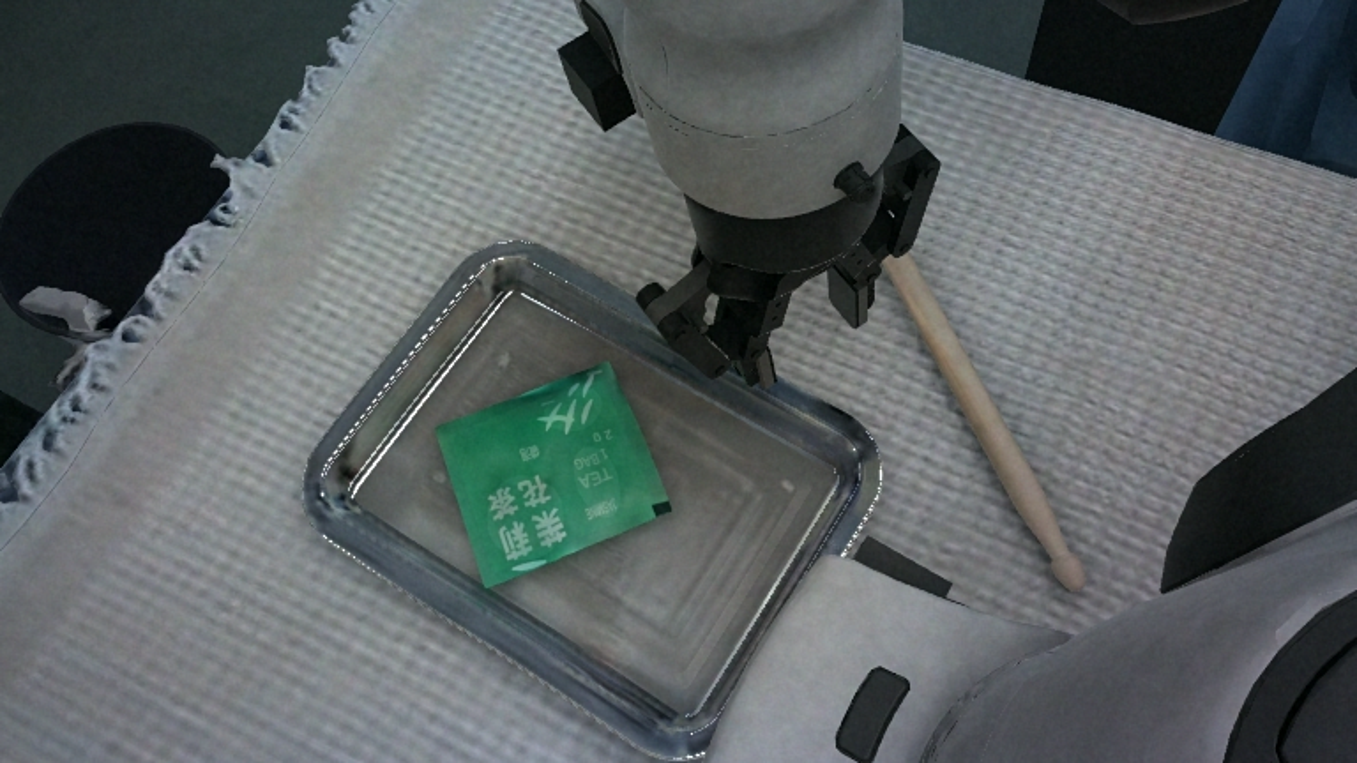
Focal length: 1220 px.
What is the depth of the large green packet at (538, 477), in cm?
61.9
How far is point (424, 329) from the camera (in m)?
0.649
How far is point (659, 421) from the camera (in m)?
0.636
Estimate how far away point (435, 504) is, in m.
0.629
